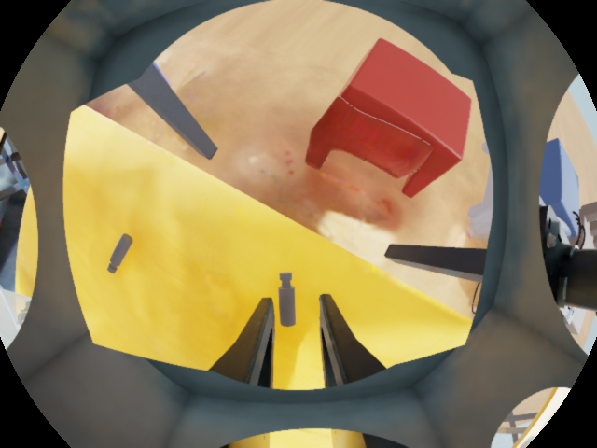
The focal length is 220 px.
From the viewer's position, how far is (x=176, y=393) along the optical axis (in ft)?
0.040

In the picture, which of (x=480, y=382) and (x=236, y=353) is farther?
(x=236, y=353)

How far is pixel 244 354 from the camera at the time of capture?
6.0 cm

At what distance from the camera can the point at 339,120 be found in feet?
1.482

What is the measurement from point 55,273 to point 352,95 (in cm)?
48.3

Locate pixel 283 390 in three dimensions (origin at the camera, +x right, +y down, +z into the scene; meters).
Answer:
(-0.001, 0.012, 0.013)

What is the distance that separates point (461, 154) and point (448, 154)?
0.033 meters

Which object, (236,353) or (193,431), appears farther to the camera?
(236,353)

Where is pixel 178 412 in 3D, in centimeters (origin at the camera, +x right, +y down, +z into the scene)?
(-0.9, 1.5, 1.1)

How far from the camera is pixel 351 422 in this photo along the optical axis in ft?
0.036

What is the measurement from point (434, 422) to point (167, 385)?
21 millimetres

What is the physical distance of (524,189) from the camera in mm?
9

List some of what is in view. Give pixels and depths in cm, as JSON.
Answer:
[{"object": "red plastic stool", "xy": [384, 90], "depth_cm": 37.0}, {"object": "grey sleeve", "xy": [287, 299], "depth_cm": 10.2}]

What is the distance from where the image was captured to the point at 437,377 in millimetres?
12

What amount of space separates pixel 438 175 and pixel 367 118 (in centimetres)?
24.3

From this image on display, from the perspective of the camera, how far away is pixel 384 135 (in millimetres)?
427

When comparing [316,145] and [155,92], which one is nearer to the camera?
[155,92]

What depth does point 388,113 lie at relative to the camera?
0.384 metres
